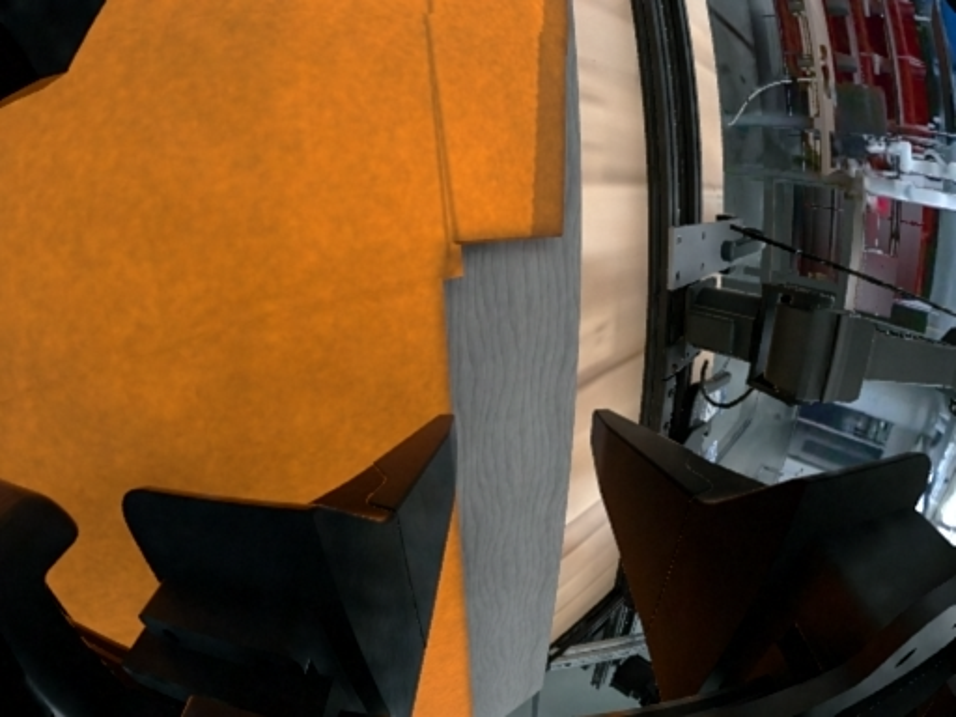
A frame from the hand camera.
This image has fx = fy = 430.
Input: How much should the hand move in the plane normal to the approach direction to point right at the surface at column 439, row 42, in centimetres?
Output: 2.3 left, 10.5 up
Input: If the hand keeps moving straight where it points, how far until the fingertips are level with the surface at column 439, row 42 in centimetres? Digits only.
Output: 2.2
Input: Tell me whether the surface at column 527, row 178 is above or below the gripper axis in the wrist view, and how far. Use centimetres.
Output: 6.6 up
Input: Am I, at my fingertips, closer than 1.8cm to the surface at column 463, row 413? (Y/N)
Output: N
